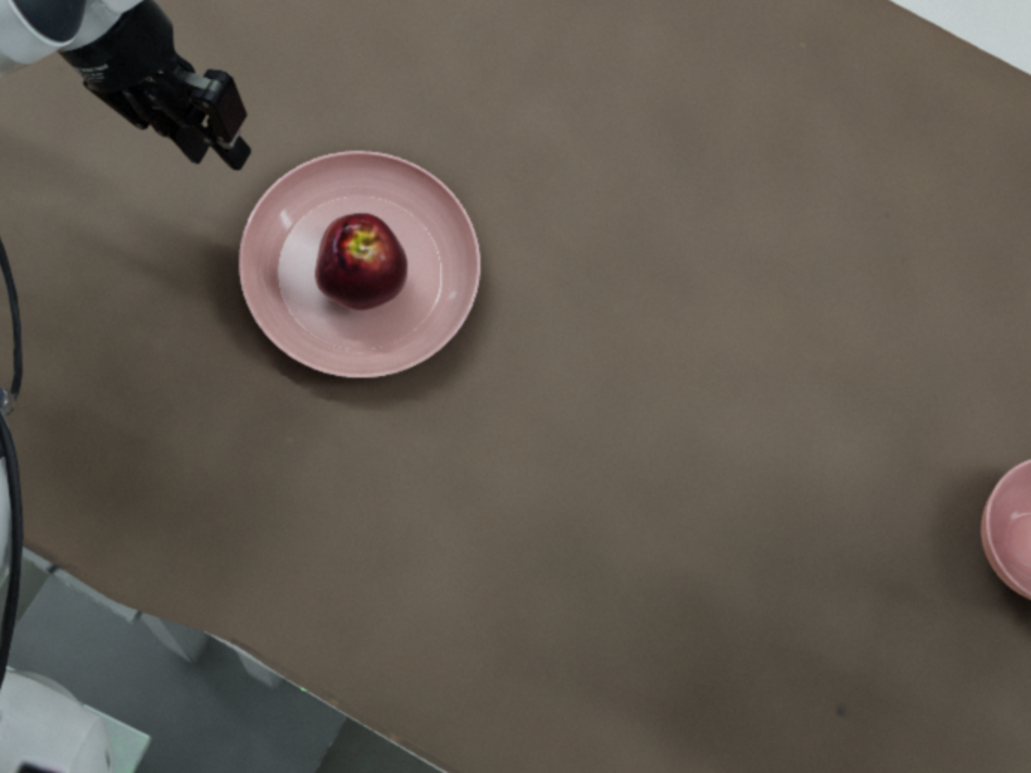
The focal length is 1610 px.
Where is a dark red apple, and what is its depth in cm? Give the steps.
Location: (364, 243)
Opposite edges: (361, 213), (361, 310)
Apparent size = 310 - 213 = 97 px
True size ~ 8.0 cm
Distance from the camera = focal length * true size / apparent size = 1610 * 8.0 / 97 = 132.8 cm
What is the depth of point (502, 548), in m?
1.28
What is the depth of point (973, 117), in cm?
144.0
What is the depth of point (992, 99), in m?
1.45
